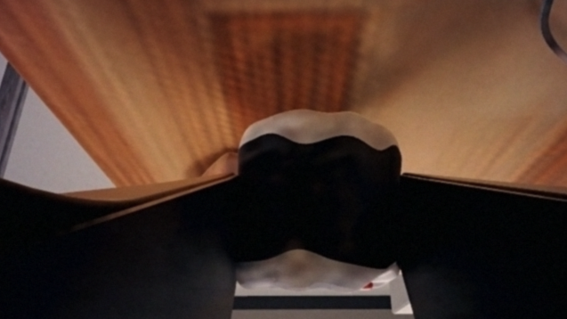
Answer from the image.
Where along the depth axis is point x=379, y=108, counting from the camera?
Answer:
0.120 m.
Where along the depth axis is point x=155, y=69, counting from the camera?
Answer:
0.106 m.
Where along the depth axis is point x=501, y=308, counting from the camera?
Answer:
0.054 m.
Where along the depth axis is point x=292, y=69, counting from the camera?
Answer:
0.106 m.
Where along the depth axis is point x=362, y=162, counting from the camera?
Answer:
0.085 m.
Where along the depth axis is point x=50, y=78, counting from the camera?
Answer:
0.109 m.
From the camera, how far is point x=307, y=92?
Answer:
0.114 m.
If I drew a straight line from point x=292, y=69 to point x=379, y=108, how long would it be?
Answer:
0.027 m.
